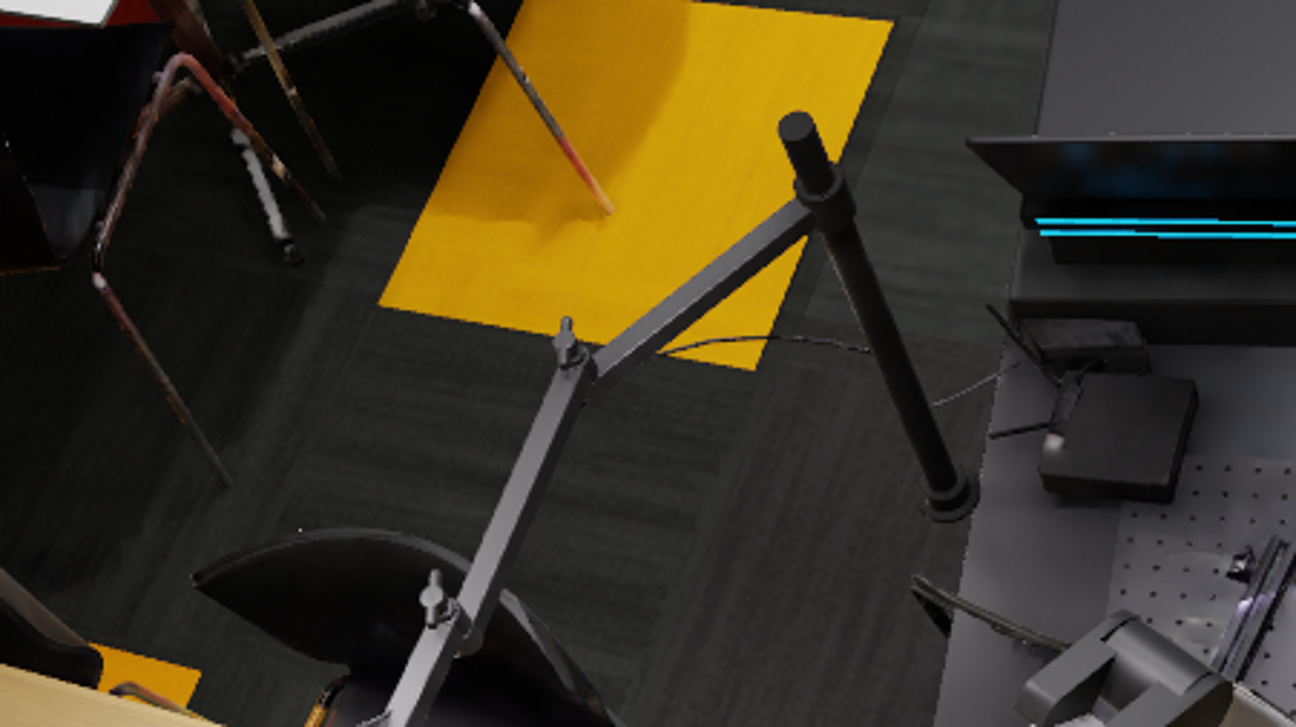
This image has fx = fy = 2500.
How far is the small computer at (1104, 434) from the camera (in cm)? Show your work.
True span ≈ 12.3 cm
Endpoints: (1048, 428), (1186, 443)
Apparent span = √((1186 − 1048)² + (443 − 428)²) = 139 px
Depth = focal length × true span ÷ apparent span = 2500 × 12.3 ÷ 139 = 221.2 cm
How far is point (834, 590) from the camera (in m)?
3.198
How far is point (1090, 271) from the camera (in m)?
2.274
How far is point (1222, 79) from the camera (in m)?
2.230
